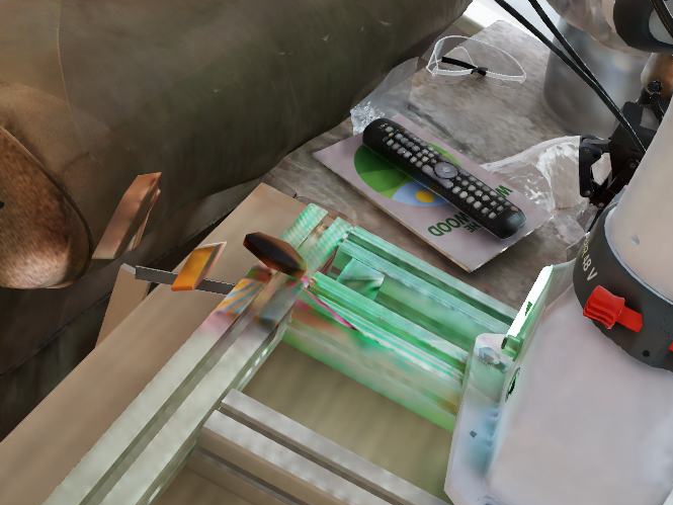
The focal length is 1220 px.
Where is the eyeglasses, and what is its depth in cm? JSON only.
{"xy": [497, 64], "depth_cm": 163.9}
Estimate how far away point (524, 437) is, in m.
0.709
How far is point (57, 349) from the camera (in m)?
1.510
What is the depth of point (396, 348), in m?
0.821
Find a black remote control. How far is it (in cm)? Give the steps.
Position in the image: (475, 201)
Edge pixels: (367, 124), (519, 229)
Span in pixels = sqrt((519 - 367)^2 + (229 - 124)^2) = 185 px
Physical span: about 21.1 cm
Distance from the camera = focal length * physical span / span in pixels = 1220 * 21.1 / 185 = 139.1 cm
